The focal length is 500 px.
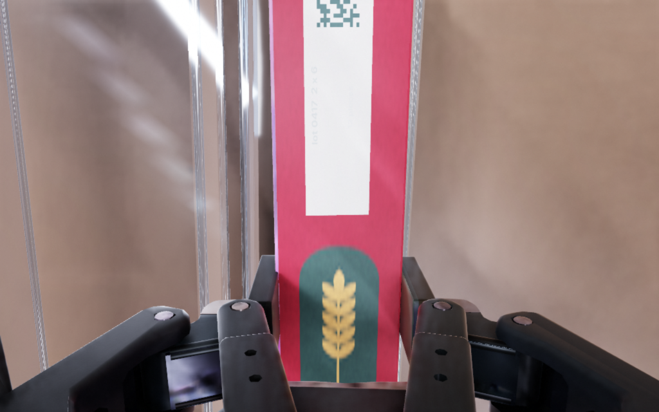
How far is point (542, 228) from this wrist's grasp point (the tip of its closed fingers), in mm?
135

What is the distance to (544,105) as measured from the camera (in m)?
0.243

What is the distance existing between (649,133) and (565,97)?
0.153 ft

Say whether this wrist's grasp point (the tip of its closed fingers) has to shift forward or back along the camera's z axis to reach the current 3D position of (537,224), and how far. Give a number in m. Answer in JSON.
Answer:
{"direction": "forward", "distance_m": 0.081}

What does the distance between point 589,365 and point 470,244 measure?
159 millimetres

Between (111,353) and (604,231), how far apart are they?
243 mm

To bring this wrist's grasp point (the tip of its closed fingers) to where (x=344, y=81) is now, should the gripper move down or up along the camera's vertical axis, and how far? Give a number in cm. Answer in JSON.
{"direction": "up", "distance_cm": 6.2}

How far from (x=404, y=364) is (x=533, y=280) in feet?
0.271

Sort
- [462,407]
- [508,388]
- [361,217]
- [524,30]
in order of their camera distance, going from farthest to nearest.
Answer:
[524,30] > [361,217] > [508,388] > [462,407]

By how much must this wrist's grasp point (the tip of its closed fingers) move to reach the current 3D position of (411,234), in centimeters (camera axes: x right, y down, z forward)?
(3.9, -1.3, 8.2)

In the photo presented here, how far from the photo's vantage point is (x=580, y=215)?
0.255 m

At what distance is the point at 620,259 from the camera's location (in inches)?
10.27

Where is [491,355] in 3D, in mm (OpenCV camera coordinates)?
(39, 36, 120)

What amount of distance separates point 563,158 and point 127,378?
22.0 cm

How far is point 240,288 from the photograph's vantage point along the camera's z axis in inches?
10.37

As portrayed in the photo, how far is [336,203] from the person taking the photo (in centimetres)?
15.1

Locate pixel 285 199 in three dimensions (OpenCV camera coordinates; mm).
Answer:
(-13, -2, 151)

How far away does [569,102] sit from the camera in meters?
0.242

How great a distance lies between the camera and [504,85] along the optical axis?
0.789 feet

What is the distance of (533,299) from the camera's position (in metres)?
0.266

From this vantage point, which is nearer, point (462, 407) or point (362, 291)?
point (462, 407)

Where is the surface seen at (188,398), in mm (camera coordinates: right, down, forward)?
(-34, 47, 122)

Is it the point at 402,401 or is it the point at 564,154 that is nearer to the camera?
the point at 402,401

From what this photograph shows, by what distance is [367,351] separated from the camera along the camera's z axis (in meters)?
0.163

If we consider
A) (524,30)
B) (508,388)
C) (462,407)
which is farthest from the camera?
(524,30)

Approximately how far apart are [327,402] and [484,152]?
0.182m

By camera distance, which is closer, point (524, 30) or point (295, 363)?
point (295, 363)
